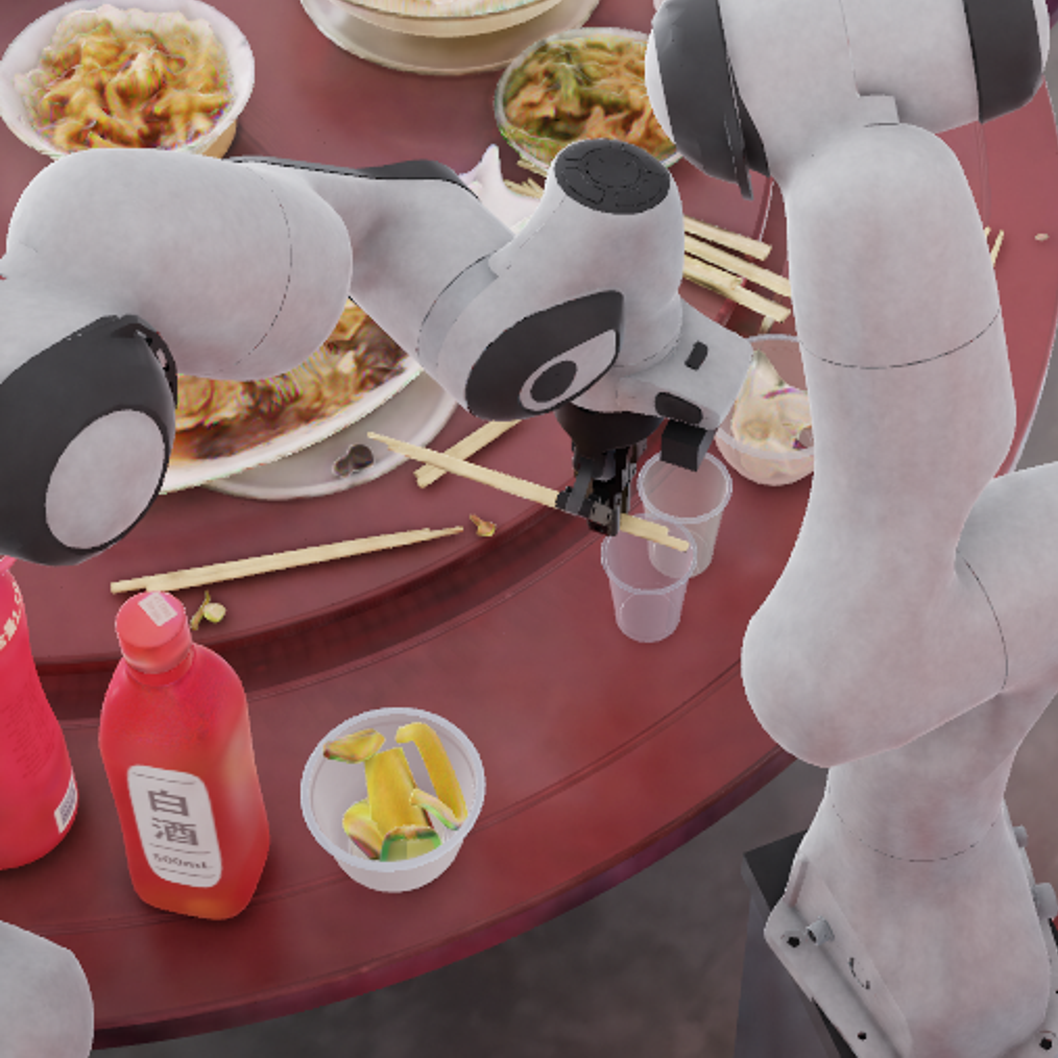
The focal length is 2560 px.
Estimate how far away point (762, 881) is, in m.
1.71
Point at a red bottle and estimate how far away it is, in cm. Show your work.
Location: (209, 823)
Endpoints: (115, 797), (256, 772)
Apparent span = sqrt((256 - 115)**2 + (797 - 772)**2) = 143 px
Physical span ~ 9.4 cm
Depth = focal length * physical span / apparent span = 2560 * 9.4 / 143 = 168.3 cm
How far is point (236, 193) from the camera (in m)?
1.25
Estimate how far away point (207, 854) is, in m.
1.61
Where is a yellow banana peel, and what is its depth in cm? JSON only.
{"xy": [391, 796], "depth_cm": 170.7}
